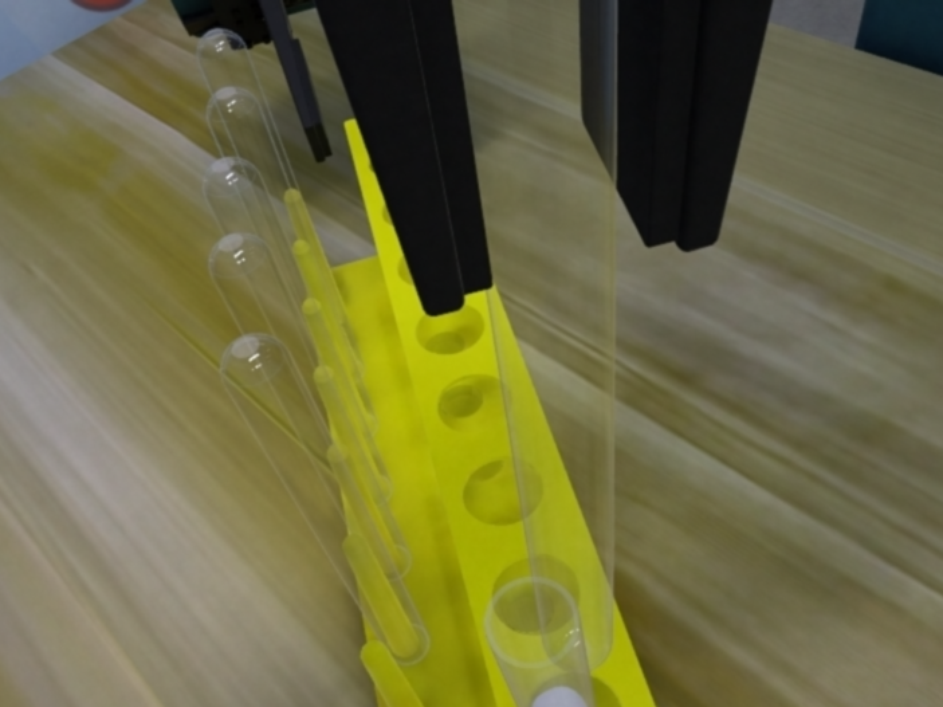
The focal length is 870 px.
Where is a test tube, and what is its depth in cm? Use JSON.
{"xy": [557, 668], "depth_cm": 13.2}
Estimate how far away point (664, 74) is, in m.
0.069
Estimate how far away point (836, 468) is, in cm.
32.1
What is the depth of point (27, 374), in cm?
42.3
